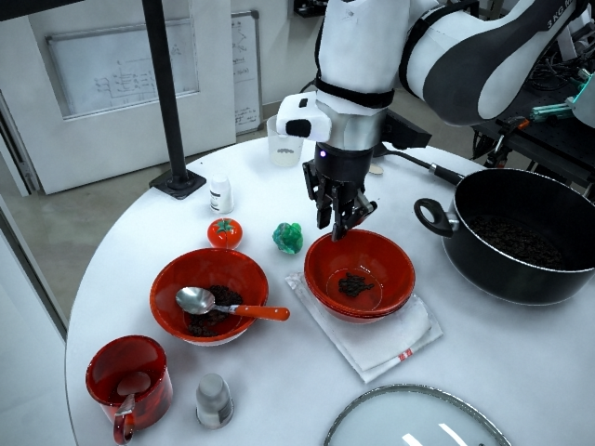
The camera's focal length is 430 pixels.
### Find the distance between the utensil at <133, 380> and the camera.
0.548 m

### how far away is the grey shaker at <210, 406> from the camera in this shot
0.489 m

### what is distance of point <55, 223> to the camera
1.751 m

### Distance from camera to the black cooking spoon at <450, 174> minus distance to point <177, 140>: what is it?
0.117 m

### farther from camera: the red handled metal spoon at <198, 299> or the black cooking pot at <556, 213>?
the black cooking pot

